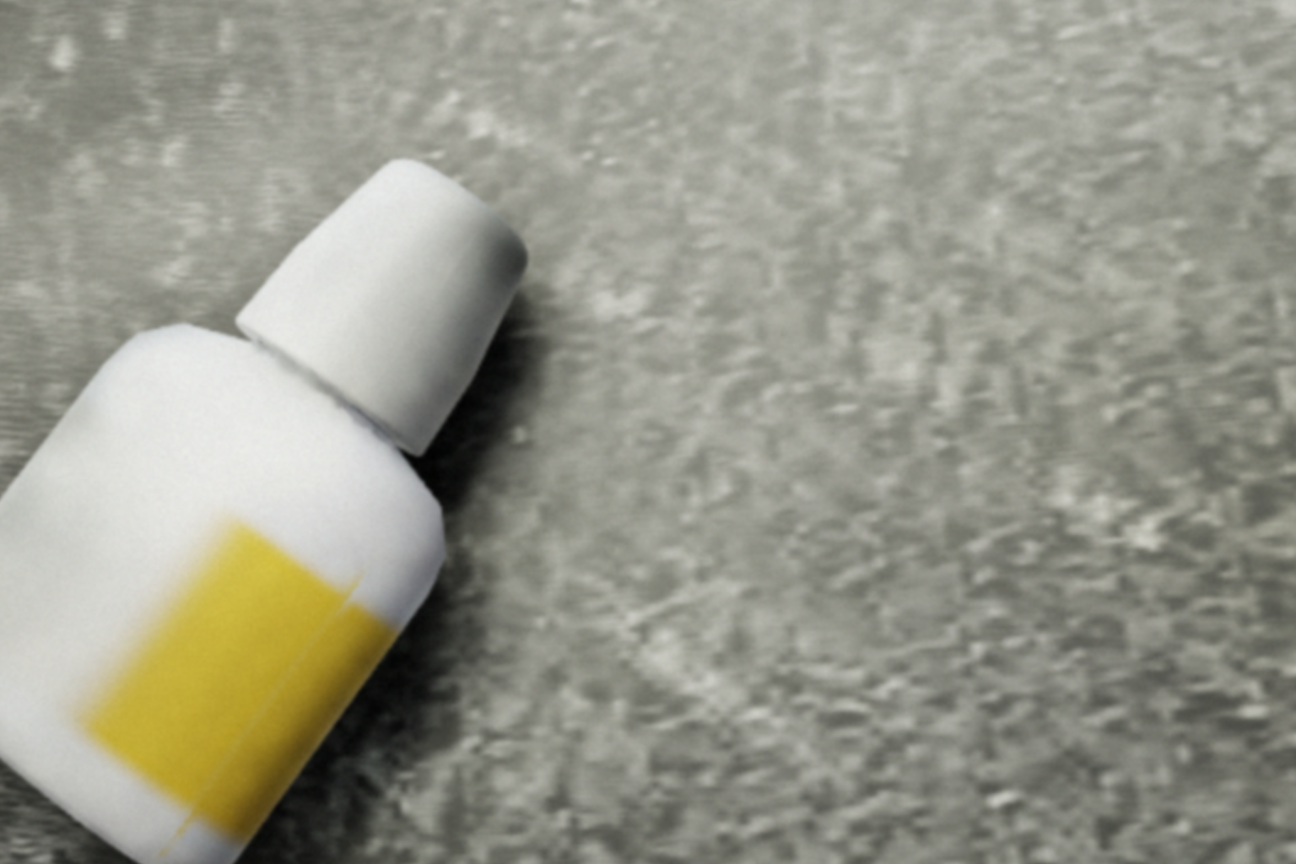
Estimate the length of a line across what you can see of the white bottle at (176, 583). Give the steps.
Physical size ≈ 3.9 cm
Edge pixels: (24, 469), (344, 709)
Size in the image = √((344 − 24)² + (709 − 469)²) = 400 px
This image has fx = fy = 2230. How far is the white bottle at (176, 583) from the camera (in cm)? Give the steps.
Distance = focal length × physical size ÷ size in the image = 2230 × 3.9 ÷ 400 = 21.7 cm
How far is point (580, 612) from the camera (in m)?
0.221
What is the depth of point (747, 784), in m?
0.212
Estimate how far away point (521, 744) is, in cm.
21.8
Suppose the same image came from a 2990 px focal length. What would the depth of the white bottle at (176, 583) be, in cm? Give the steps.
Distance = focal length × physical size ÷ size in the image = 2990 × 3.9 ÷ 400 = 29.2 cm
